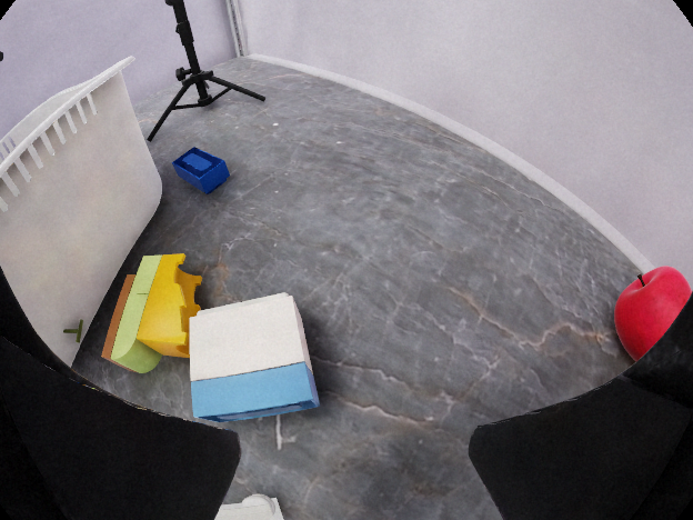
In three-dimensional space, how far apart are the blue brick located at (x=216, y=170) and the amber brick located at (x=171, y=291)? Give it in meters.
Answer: My estimate is 0.138 metres.
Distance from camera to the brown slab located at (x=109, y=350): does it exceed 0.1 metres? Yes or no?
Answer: Yes
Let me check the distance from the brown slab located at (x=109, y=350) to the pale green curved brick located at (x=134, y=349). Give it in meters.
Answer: 0.021 metres or so.
